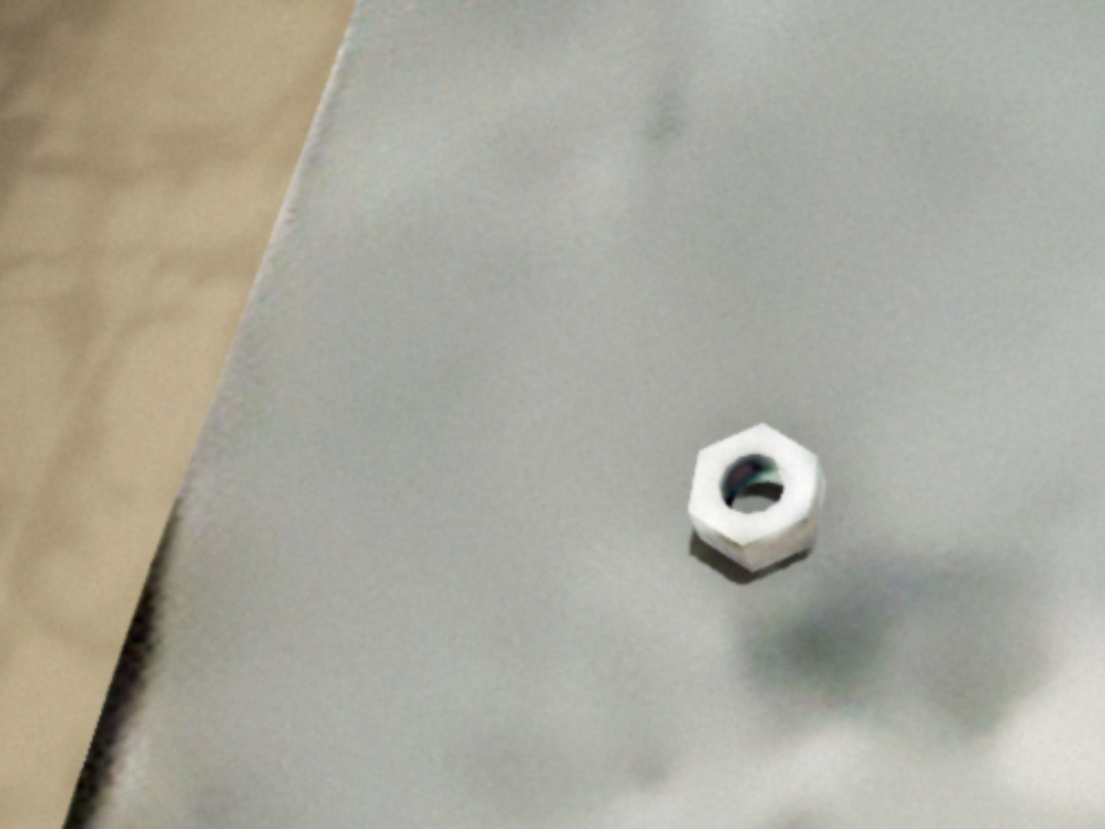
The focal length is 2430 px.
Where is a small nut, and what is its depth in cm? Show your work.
Position in the image: (766, 539)
Endpoints: (695, 524), (822, 470)
Size in pixels = sqrt((822 - 695)^2 + (524 - 470)^2) = 138 px
Physical size ≈ 1.7 cm
Depth = focal length * physical size / size in pixels = 2430 * 1.7 / 138 = 29.9 cm
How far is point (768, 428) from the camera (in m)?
0.30
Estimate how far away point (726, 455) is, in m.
0.30
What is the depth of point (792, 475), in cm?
29.2
